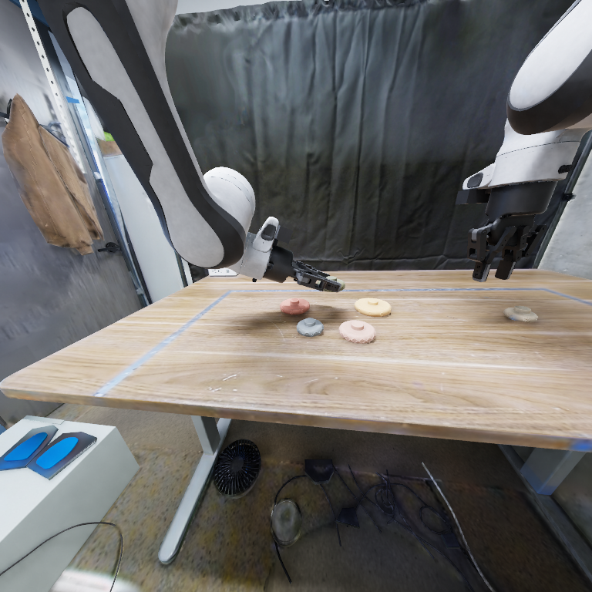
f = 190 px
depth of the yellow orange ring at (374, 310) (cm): 48
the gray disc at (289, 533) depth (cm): 68
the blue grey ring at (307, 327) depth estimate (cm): 42
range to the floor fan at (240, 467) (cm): 86
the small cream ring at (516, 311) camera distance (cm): 44
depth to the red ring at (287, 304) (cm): 54
